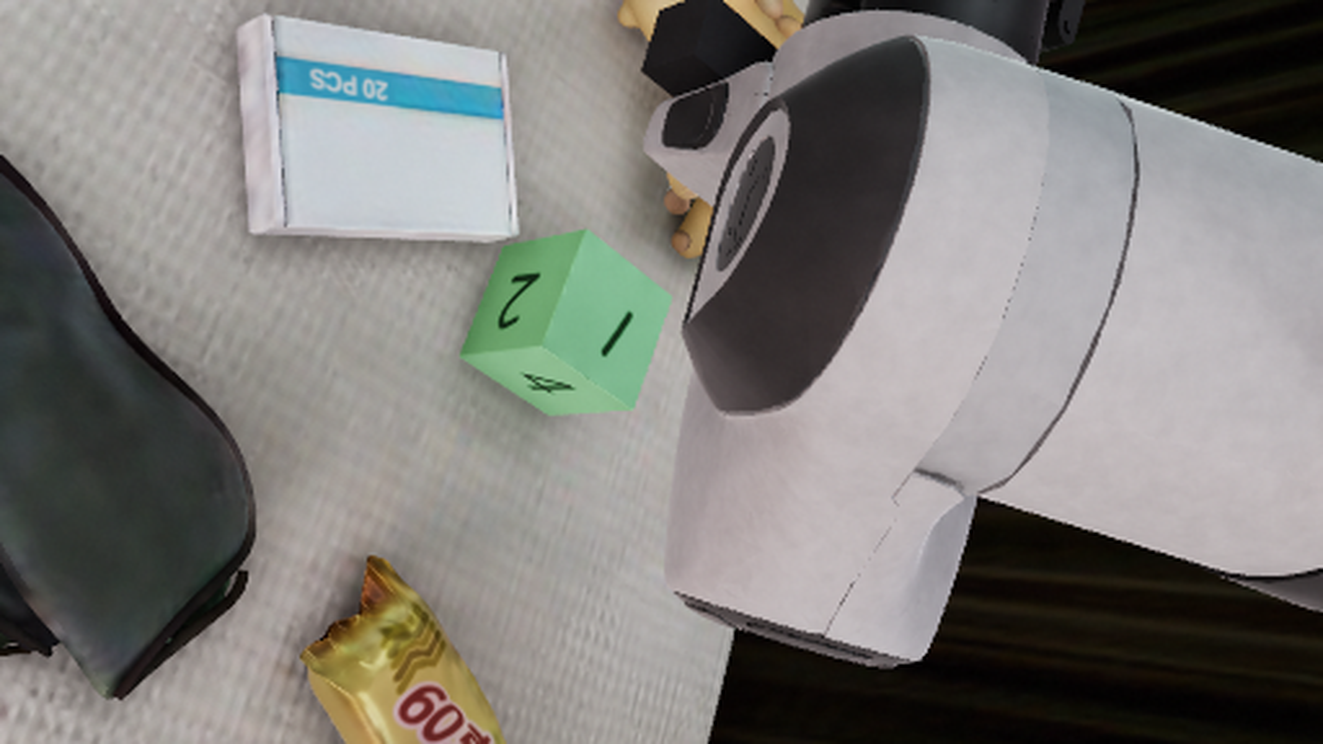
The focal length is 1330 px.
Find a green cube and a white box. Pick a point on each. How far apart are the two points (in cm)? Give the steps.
Green cube: pixel (572, 311), depth ≈ 62.9 cm
White box: pixel (427, 166), depth ≈ 62.5 cm
Gap across the image ≈ 9.6 cm
Depth gap = 62.9 - 62.5 = 0.4 cm
Distance = √(gap across the image² + depth gap²) = √(9.6² + 0.4²) = 9.6 cm
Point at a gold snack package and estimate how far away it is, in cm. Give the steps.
Location: (373, 652)
Edges: (331, 716), (450, 640)
Size in the image = √((450 - 331)² + (716 - 640)²) = 141 px
Physical size ≈ 6.1 cm
Depth = focal length · physical size / size in the image = 1330 · 6.1 / 141 = 57.5 cm
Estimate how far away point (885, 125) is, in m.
0.262
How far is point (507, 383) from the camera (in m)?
0.675
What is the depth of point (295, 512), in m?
0.595
